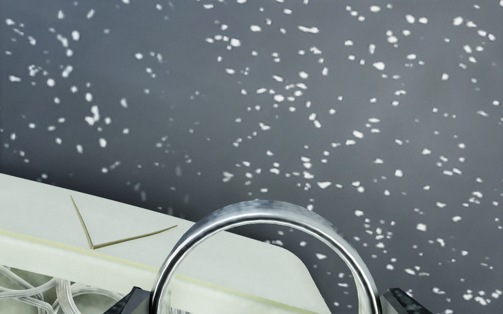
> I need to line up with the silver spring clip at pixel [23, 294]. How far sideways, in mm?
Close to 127 millimeters to the left.
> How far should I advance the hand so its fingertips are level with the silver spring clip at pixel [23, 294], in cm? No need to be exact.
Something like 9 centimeters.
